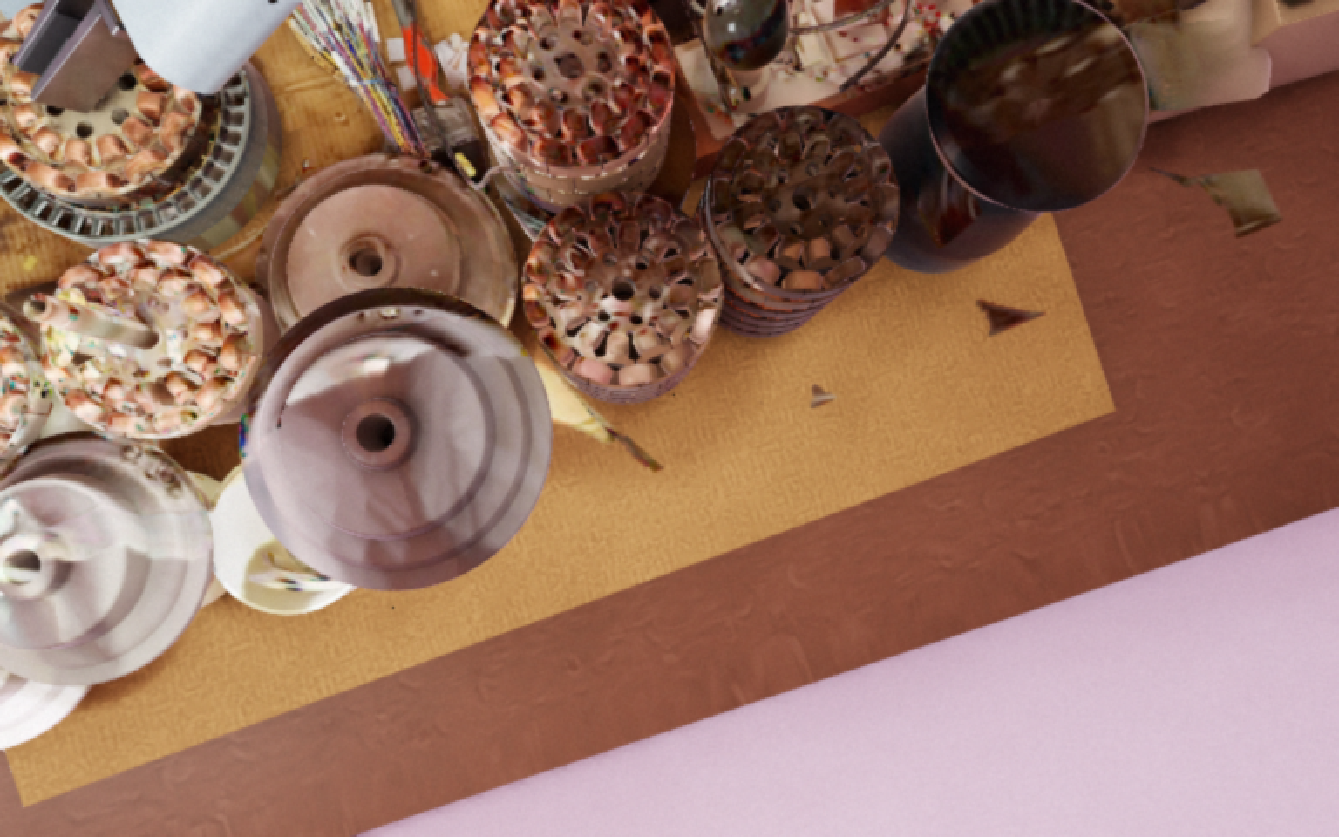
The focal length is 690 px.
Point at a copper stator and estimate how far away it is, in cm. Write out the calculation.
Position in the image: (124, 389)
Endpoints: (59, 399), (242, 280)
Size in pixels = sqrt((242 - 59)^2 + (399 - 280)^2) = 218 px
Real size: about 12.7 cm
Depth = focal length * real size / size in pixels = 690 * 12.7 / 218 = 40.2 cm
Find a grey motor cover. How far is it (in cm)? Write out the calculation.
Position in the image: (89, 602)
Endpoints: (107, 432), (107, 681)
Size in pixels = 681 - 432 = 249 px
Real size: about 14.6 cm
Depth = focal length * real size / size in pixels = 690 * 14.6 / 249 = 40.5 cm
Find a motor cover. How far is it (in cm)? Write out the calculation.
Position in the image: (415, 379)
Endpoints: (286, 548), (506, 327)
Size in pixels = sqrt((506 - 286)^2 + (548 - 327)^2) = 312 px
Real size: about 16.8 cm
Depth = focal length * real size / size in pixels = 690 * 16.8 / 312 = 37.2 cm
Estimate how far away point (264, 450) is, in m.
0.367
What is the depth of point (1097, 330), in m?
0.548
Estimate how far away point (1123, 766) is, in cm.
31.5
